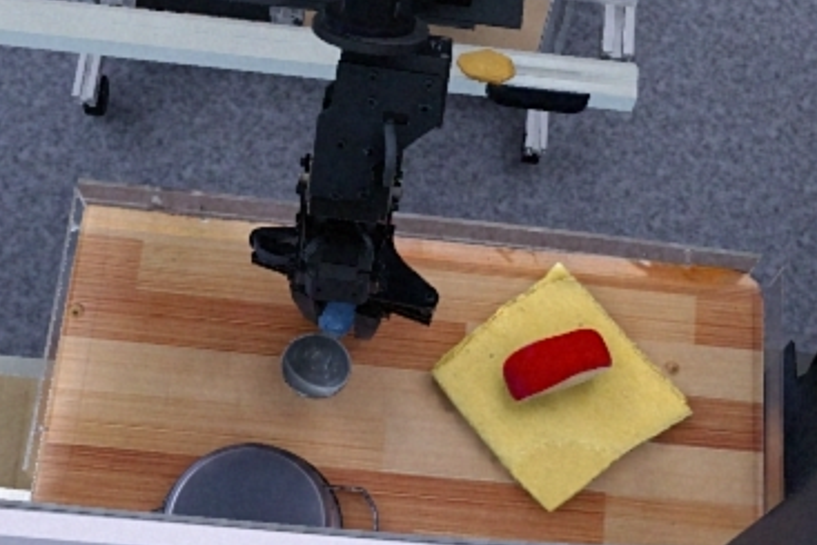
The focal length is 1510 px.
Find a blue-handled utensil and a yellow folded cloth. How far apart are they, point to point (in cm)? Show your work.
Blue-handled utensil: at (310, 370), depth ≈ 81.7 cm
Yellow folded cloth: at (595, 417), depth ≈ 85.0 cm
Gap in the image plane ≈ 15.8 cm
Depth gap = 85.0 − 81.7 = 3.3 cm
Distance = √(gap in the image plane² + depth gap²) = √(15.8² + 3.3²) = 16.1 cm
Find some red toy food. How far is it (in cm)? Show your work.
Position in the image: (568, 361)
Edges: (505, 379), (607, 345)
Size in pixels = √((607 − 505)² + (379 − 345)²) = 108 px
True size ≈ 6.0 cm
Distance from the camera = focal length × true size / size in pixels = 1510 × 6.0 / 108 = 83.9 cm
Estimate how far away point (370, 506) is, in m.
0.816
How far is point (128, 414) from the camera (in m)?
0.821
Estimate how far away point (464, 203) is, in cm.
154.3
